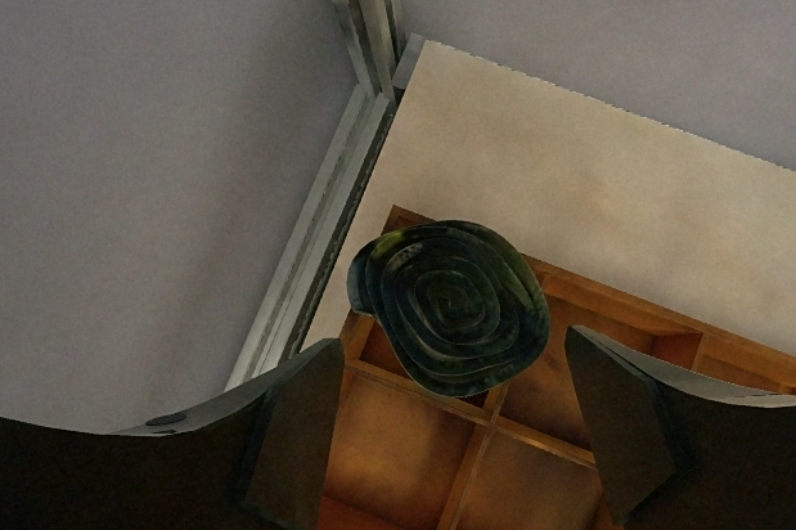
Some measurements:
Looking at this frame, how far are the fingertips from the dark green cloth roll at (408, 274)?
Roughly 43 mm.
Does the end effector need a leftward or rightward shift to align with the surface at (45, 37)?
Left.
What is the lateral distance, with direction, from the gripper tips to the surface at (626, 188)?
Right: 120 mm.
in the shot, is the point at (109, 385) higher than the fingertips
No.
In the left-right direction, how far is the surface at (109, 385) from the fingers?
Left: 166 mm.
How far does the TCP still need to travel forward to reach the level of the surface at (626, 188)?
Roughly 132 mm.
